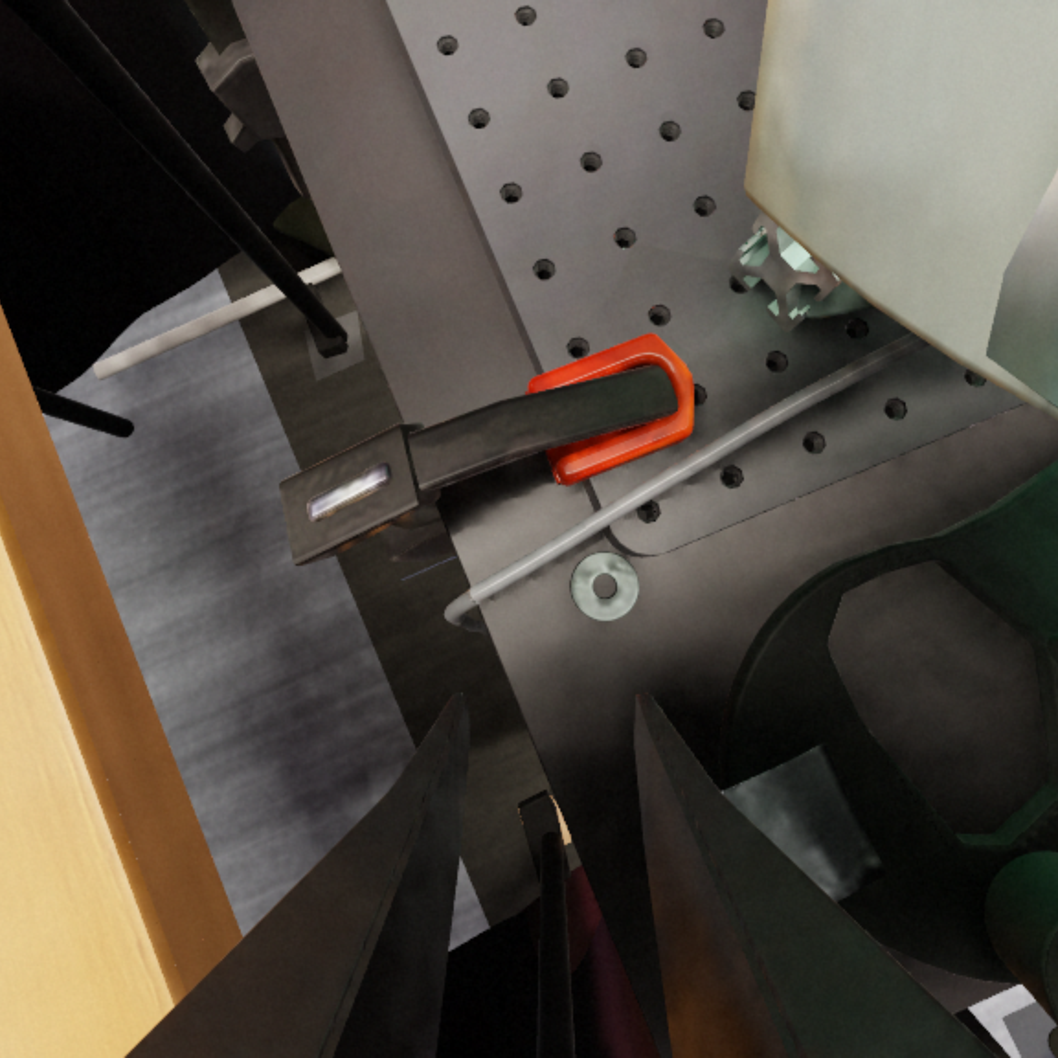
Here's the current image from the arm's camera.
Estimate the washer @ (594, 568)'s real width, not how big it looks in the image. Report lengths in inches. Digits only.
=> 0.8
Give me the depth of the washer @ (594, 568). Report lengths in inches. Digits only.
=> 5.8
